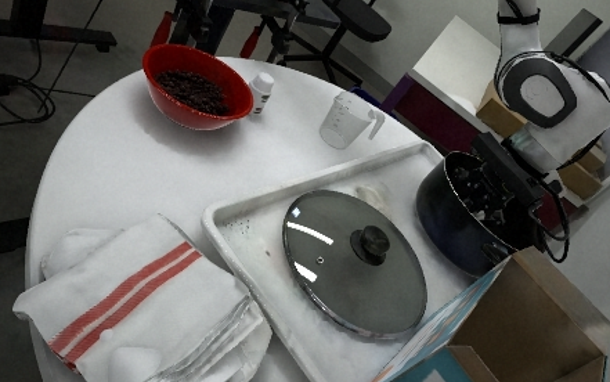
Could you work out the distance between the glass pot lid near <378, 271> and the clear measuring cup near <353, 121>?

0.290m

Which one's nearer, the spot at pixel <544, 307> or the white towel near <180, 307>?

the white towel near <180, 307>

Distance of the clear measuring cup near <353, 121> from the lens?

0.786m

